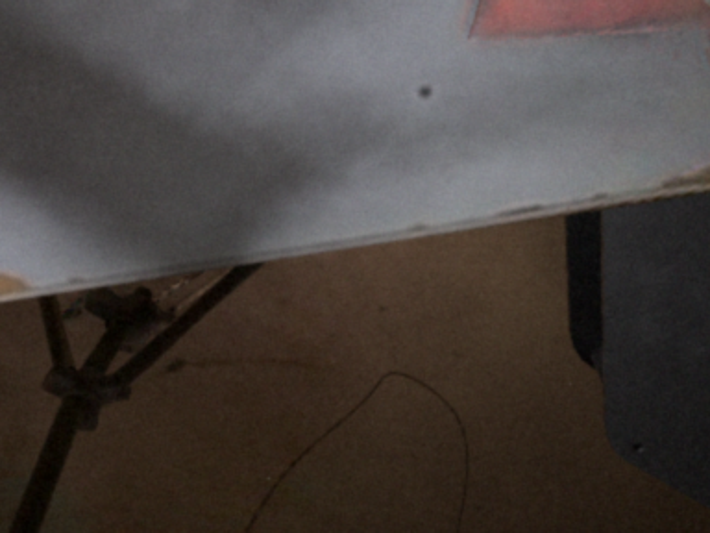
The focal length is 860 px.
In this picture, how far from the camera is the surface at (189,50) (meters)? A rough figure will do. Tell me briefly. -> The z-distance from the camera to the surface at (189,50) is 0.21 m.
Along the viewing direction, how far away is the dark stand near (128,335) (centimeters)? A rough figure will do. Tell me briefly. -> Relative to the camera, the dark stand near (128,335) sits at a depth of 80 cm.
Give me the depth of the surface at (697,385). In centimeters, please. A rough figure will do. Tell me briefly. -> From the lens, the surface at (697,385) is about 78 cm away.
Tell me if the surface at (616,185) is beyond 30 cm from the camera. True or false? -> False.
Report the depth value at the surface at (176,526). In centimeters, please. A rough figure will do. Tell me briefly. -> In camera coordinates, the surface at (176,526) has a depth of 146 cm.
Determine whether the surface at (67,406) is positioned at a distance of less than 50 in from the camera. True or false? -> True.
